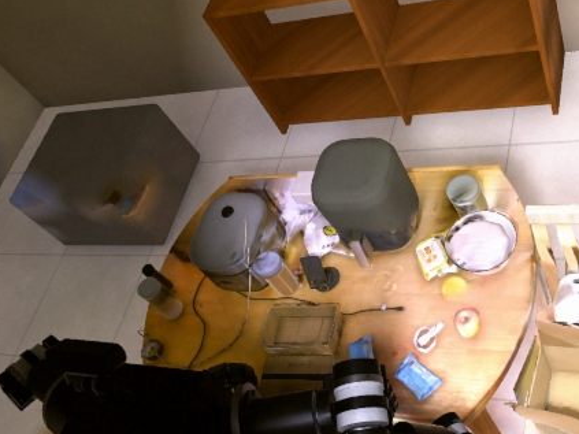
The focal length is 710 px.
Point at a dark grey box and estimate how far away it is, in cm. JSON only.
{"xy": [130, 200], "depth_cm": 342.1}
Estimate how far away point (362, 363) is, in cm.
133.6
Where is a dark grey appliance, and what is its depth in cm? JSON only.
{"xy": [379, 200], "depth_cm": 197.7}
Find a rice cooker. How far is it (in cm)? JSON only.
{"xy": [218, 234], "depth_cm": 219.3}
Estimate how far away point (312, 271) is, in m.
2.148
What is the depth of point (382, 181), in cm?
197.5
